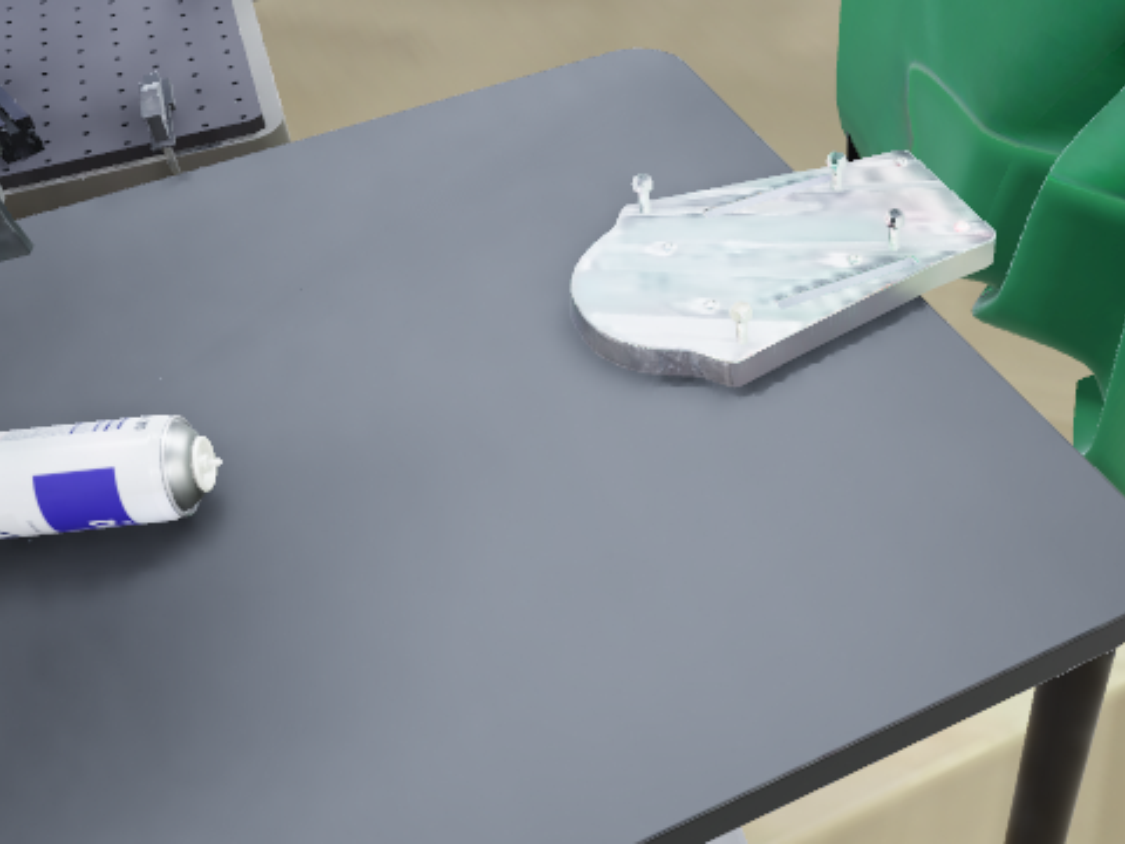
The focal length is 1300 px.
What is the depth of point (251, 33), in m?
1.177
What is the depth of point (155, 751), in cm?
63.7
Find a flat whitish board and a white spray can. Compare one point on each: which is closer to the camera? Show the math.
Flat whitish board: pixel (798, 254), depth ~ 86.0 cm
White spray can: pixel (15, 479), depth ~ 70.5 cm
Depths: 70.5 < 86.0
Closer: white spray can
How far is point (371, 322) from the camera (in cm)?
87.0
